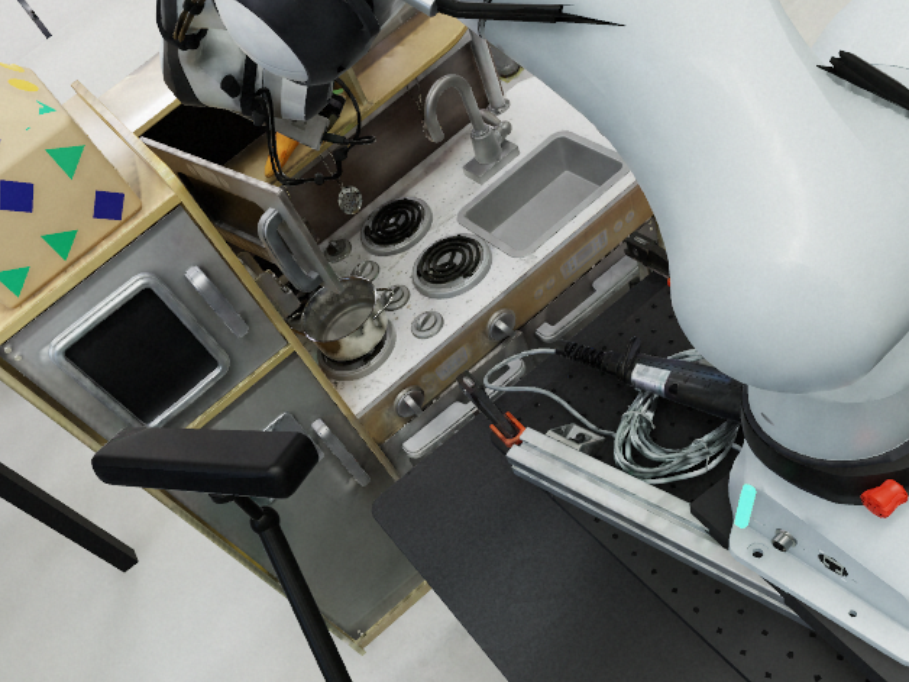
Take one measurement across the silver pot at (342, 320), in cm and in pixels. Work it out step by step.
Actual size ≈ 12.6 cm
Opposite edges: (317, 347), (376, 288)
Apparent size = √((376 - 317)² + (347 - 288)²) = 83 px
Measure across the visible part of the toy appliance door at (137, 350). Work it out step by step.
Actual size ≈ 24.8 cm
Opposite edges: (65, 408), (234, 274)
Apparent size = √((234 - 65)² + (408 - 274)²) = 216 px
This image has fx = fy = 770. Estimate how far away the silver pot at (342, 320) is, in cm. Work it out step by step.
Depth = focal length · actual size / apparent size = 770 · 12.6 / 83 = 116.9 cm
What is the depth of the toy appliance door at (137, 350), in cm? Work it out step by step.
Depth = focal length · actual size / apparent size = 770 · 24.8 / 216 = 88.4 cm
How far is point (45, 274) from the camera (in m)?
0.79
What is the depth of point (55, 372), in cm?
85.0
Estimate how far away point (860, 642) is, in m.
0.56
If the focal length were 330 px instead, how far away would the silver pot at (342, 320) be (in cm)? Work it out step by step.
Depth = focal length · actual size / apparent size = 330 · 12.6 / 83 = 50.1 cm
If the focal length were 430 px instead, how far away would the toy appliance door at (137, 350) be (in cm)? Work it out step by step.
Depth = focal length · actual size / apparent size = 430 · 24.8 / 216 = 49.4 cm
